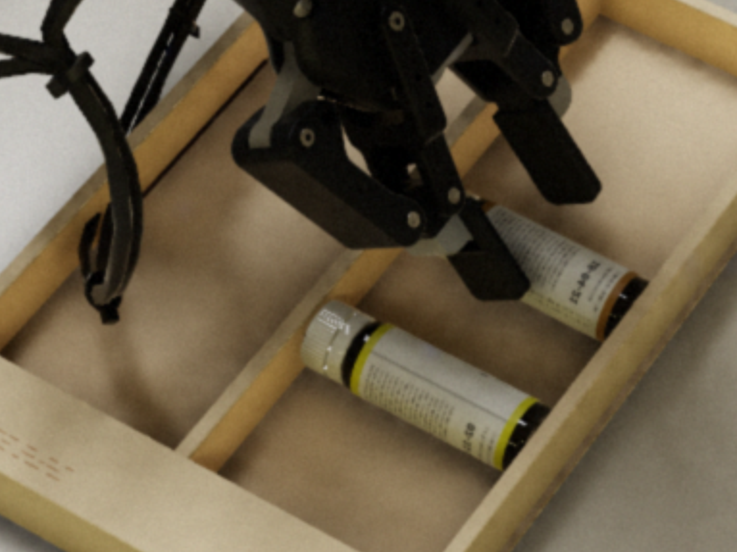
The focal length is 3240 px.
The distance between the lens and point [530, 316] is 1.018 metres.
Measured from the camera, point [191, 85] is 1.049 metres away.
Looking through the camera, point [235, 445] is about 0.986 metres away.
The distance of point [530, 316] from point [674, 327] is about 0.045 metres.
